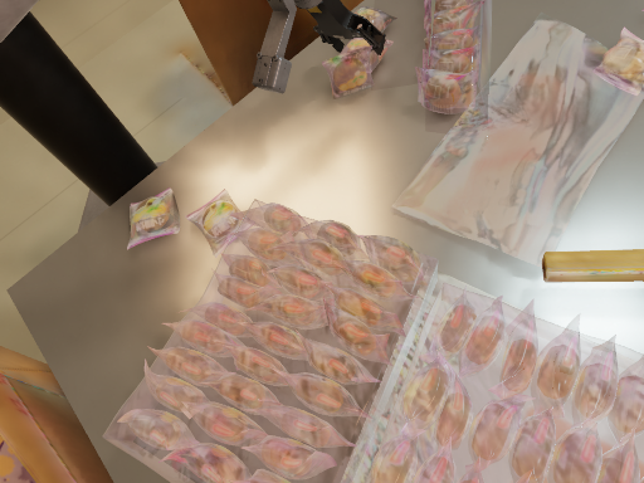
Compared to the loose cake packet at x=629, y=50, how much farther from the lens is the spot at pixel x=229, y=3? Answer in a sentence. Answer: The extra depth of the spot at pixel x=229, y=3 over the loose cake packet at x=629, y=50 is 56.9 cm.
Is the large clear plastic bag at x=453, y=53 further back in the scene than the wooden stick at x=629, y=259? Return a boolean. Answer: true
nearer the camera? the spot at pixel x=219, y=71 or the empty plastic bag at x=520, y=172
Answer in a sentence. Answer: Of the spot at pixel x=219, y=71 and the empty plastic bag at x=520, y=172, the shallower in depth is the empty plastic bag at x=520, y=172.
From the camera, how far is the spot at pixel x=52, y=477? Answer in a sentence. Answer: The estimated depth of the spot at pixel x=52, y=477 from the camera is 59.4 cm.
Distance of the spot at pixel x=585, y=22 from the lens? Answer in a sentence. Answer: The camera sees the spot at pixel x=585, y=22 at a depth of 73.1 cm.
